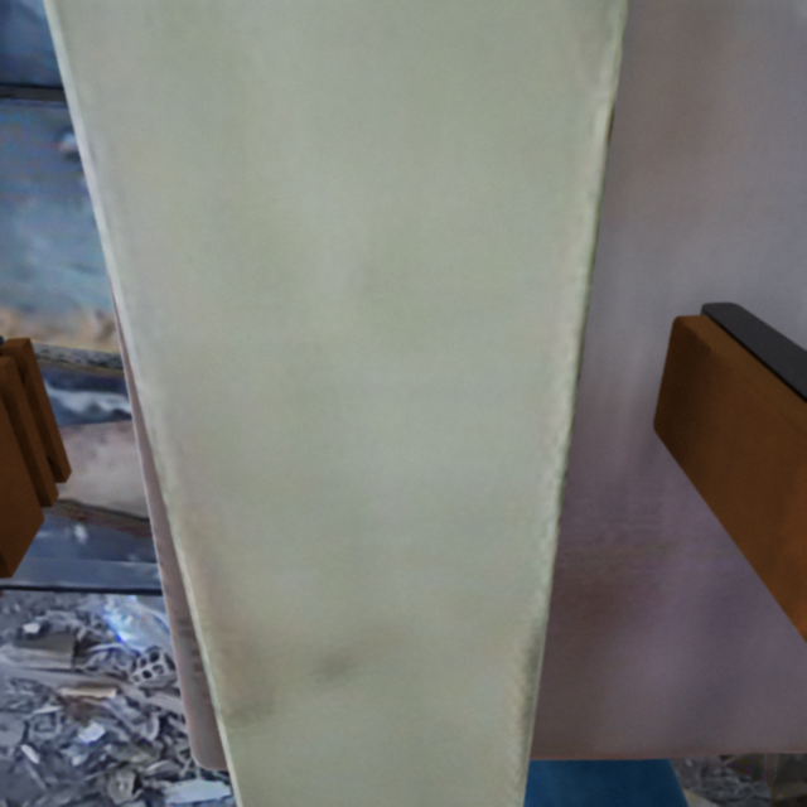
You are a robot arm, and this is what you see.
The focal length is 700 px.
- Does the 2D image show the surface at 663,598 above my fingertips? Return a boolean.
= false
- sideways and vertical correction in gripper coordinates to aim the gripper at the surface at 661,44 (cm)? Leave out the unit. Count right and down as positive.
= 3.4, -3.1
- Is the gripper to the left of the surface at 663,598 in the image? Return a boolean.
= true
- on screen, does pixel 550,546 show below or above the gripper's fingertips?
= below
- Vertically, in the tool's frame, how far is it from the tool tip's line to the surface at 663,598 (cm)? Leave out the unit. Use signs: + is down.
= 5.4
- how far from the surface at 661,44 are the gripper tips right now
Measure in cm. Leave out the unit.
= 5.0
